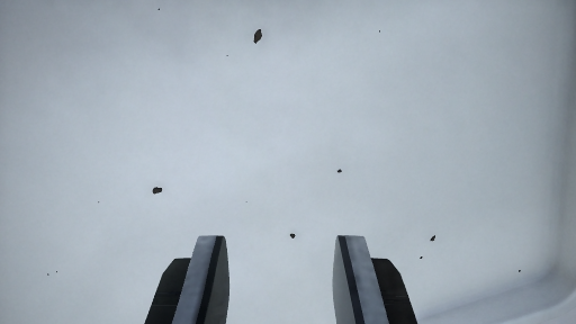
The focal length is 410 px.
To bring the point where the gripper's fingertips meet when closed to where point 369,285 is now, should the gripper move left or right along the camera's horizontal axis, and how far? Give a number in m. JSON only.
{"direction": "right", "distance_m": 0.020}

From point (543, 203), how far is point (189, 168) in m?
0.232

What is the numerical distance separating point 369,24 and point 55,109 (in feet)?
0.509

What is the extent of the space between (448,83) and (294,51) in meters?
0.087

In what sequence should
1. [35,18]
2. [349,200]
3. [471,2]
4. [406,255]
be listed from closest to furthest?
[35,18], [471,2], [349,200], [406,255]

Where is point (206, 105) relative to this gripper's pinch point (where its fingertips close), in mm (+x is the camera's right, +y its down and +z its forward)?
(-39, -56, 95)

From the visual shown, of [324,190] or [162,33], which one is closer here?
[162,33]

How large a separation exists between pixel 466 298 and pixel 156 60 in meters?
0.271

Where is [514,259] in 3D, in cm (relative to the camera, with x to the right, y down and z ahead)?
(16.4, 7.0, 29.9)

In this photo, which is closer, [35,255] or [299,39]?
[299,39]

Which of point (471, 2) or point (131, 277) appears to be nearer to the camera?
point (471, 2)

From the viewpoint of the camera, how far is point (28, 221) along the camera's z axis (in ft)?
0.723

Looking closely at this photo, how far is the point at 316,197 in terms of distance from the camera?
24.4 cm

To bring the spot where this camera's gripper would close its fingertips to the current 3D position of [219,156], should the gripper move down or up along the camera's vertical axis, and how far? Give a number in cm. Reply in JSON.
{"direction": "up", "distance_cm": 3.0}

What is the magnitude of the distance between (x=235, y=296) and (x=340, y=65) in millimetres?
163

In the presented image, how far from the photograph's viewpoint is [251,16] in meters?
0.189

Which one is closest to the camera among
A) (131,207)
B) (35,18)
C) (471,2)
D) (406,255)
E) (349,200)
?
(35,18)

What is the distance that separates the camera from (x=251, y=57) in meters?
0.198

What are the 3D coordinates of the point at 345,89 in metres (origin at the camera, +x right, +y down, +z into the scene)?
(0.030, -0.038, 0.214)

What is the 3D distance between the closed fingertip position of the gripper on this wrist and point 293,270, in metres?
0.163

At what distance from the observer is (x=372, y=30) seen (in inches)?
7.95

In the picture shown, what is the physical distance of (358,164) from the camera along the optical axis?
23.8cm

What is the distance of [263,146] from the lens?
0.729ft

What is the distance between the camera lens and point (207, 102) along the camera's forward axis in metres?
0.205

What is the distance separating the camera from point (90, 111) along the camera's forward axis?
0.198m

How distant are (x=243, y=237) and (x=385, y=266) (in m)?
0.159

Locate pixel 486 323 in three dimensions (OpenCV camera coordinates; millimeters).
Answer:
(142, 115, 295)
